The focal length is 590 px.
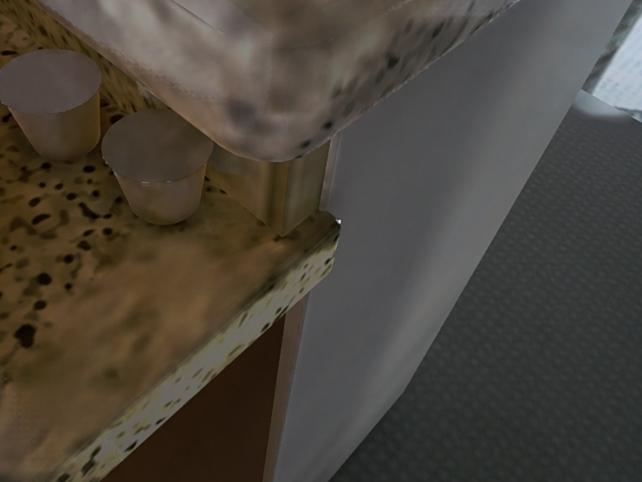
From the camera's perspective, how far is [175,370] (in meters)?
0.174

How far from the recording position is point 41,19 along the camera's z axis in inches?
9.23

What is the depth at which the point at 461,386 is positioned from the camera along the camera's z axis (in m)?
1.103

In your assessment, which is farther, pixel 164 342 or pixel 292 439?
pixel 292 439

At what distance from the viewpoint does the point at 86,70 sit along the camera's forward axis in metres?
0.204

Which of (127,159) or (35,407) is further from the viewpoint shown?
(127,159)

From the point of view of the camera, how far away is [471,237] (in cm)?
55.7

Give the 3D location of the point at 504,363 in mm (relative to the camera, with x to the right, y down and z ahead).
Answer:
(354, 236, 1141)

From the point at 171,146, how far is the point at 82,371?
0.237 feet

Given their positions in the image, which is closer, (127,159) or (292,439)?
(127,159)

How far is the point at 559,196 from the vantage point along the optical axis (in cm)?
142.7

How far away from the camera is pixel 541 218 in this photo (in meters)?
1.377

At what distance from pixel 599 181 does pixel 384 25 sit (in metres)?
1.538

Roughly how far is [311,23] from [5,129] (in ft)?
0.571

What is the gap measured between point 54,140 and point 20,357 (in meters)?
0.076

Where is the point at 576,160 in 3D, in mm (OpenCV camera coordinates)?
(654, -205, 1510)

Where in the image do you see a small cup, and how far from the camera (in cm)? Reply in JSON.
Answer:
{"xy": [171, 147], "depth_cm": 18.6}

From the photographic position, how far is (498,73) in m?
0.284
